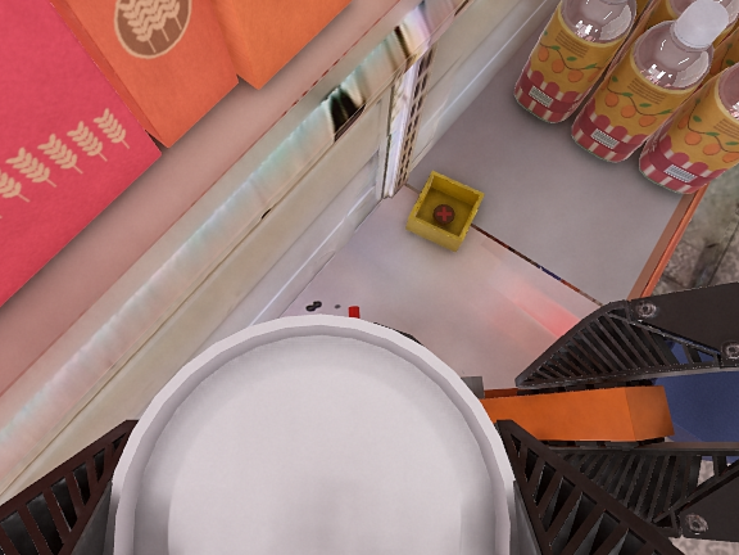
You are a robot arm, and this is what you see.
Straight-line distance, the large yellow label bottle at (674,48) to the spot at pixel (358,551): 19.6 in.
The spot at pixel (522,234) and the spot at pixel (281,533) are 19.5 in apart.
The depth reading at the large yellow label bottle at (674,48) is 16.6 in.
